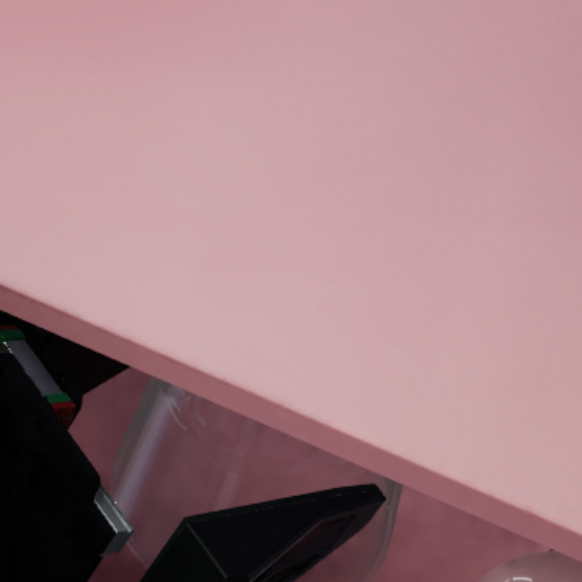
[request] What distance separates the surface at (14,200) from the surface at (120,419) in millimeters? Just the number.
[reply] 172
[request] The surface at (308,218) to the surface at (440,74), how far in millimeters? Just the number.
[reply] 57
[request] Is the surface at (414,22) less than 800 mm out from the lens?
[reply] no
